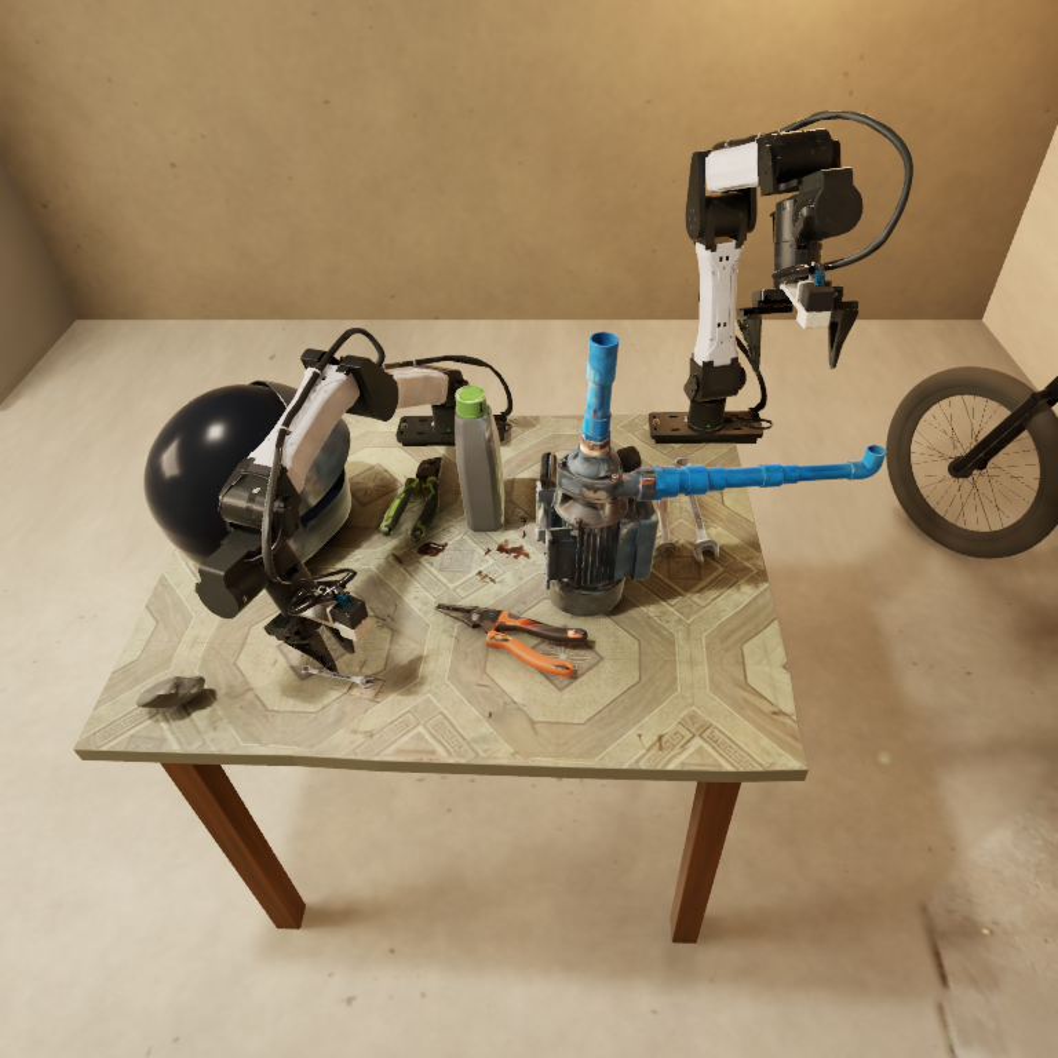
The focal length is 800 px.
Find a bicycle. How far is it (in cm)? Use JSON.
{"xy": [1022, 408], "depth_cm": 192.3}
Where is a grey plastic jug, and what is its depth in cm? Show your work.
Pixel: (480, 431)
Opposite edges: (459, 471), (501, 467)
Size in the image = sqrt((501 - 459)^2 + (471 - 467)^2) = 42 px
Physical size ≈ 6.3 cm
Distance = focal length * physical size / size in the image = 800 * 6.3 / 42 = 120.0 cm
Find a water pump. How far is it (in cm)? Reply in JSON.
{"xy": [579, 517], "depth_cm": 103.5}
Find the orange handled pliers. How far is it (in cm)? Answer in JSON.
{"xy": [506, 623], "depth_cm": 112.7}
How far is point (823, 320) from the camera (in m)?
0.920
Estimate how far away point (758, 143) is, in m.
0.991
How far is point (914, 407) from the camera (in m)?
2.248
